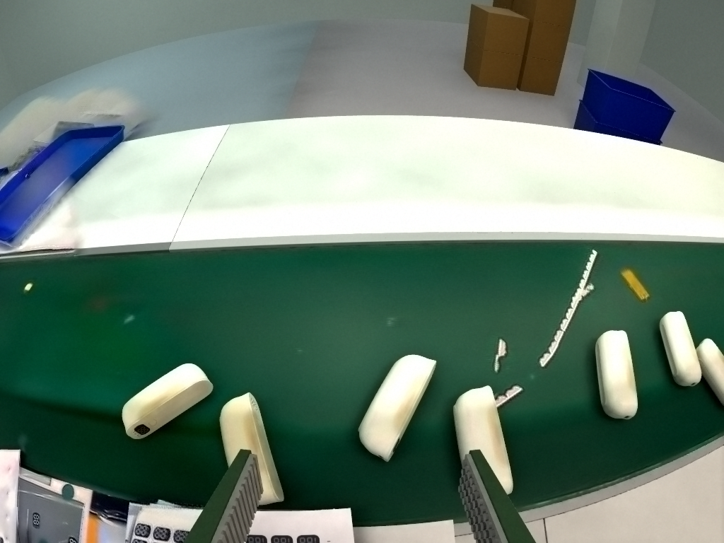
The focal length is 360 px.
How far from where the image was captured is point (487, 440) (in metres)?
0.292

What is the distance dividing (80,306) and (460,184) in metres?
0.635

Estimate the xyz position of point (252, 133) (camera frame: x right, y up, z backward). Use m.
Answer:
(-0.234, 0.294, -0.712)

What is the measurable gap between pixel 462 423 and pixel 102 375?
1.376 ft

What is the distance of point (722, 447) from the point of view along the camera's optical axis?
26.3 cm

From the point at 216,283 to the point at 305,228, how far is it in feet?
0.488

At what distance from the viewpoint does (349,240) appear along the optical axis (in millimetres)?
496

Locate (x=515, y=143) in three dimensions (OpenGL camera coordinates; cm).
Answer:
(32.2, 26.8, -68.7)

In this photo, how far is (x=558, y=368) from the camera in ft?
1.215

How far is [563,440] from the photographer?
314mm

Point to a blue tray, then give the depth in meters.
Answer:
[29,201], 0.606 meters

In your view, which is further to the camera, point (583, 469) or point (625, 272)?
point (625, 272)

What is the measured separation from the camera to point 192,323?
41.4 centimetres

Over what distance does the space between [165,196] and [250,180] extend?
163mm

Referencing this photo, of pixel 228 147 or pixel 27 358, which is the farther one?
pixel 228 147

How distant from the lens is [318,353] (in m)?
0.391

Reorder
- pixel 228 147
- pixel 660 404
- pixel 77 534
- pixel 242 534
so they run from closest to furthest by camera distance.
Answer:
1. pixel 242 534
2. pixel 77 534
3. pixel 660 404
4. pixel 228 147

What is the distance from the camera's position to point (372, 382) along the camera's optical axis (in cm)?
36.8
